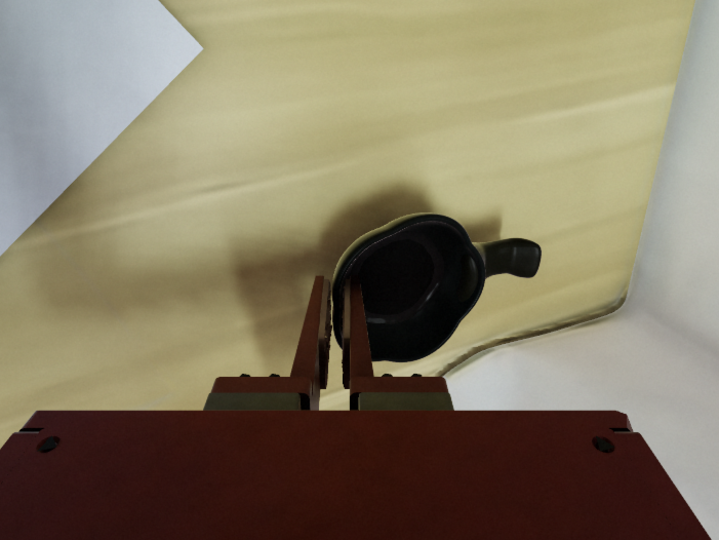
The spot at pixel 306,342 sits 15.2 centimeters from the camera.
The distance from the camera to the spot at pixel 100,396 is 22.0 centimeters.
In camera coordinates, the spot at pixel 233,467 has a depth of 10.0 centimeters.
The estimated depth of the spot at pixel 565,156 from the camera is 25.3 centimeters.
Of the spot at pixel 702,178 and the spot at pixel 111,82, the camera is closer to the spot at pixel 111,82.
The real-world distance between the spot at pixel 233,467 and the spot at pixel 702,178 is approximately 28.4 centimeters.
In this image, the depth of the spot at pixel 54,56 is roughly 15.2 centimeters.
